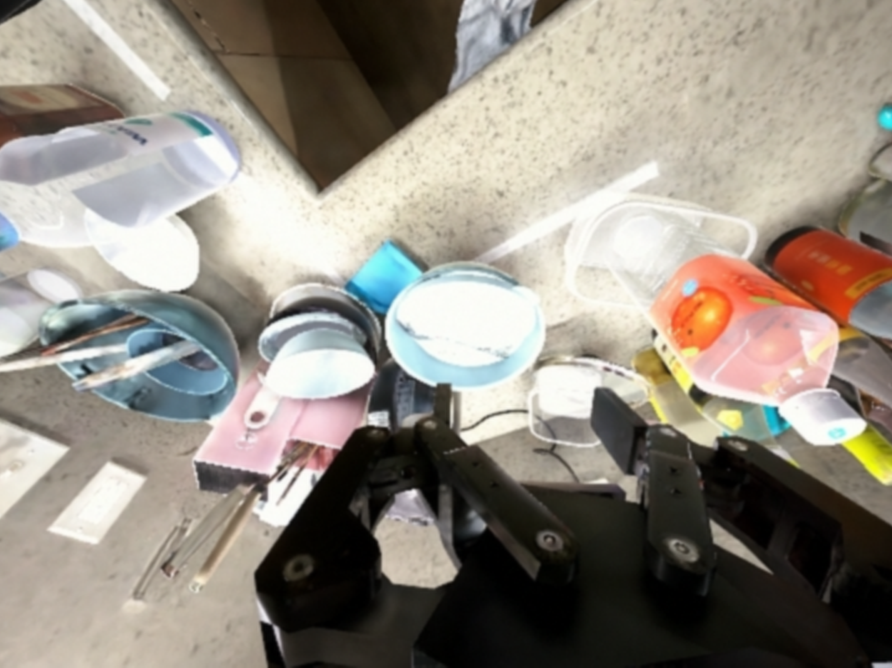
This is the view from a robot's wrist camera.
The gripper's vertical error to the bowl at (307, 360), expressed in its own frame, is 10.4 cm down.
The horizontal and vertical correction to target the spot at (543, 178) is 7.4 cm right and 15.7 cm up.
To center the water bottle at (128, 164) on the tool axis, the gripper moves 30.2 cm left and 13.9 cm up.
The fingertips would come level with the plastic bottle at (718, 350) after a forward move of 9.8 cm.
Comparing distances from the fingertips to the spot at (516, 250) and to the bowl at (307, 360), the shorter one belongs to the spot at (516, 250).
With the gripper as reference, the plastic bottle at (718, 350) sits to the right.
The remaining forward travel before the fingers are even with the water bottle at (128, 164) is 12.9 cm.
